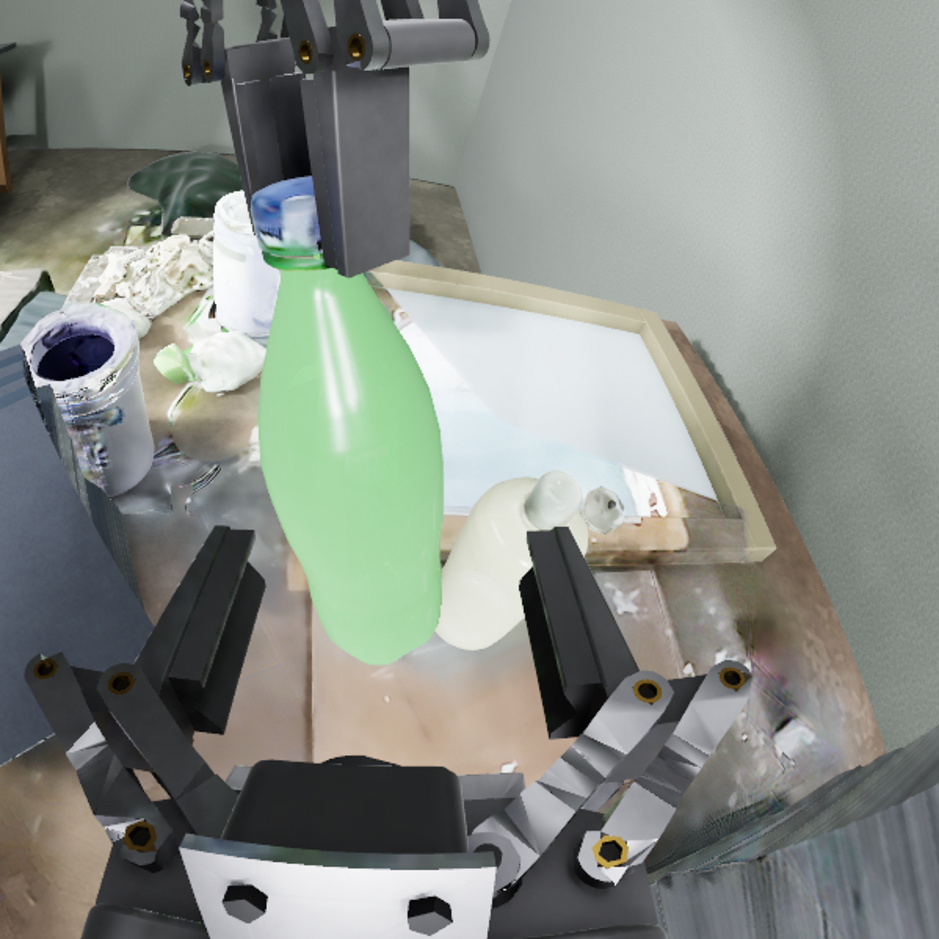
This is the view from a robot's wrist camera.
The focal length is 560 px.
Please say whether the green bottle seen at x=351, y=422 lies to the right of the robot's hand. Return a boolean.
False

Check which is nearer my gripper tips — the spot at x=398, y=223 or the spot at x=177, y=557.
The spot at x=398, y=223

Could you tell me how far to the left or right the spot at x=193, y=503 is from the fingers?
20.2 centimetres left

i need the depth for the green bottle seen at x=351, y=422
17.8 centimetres

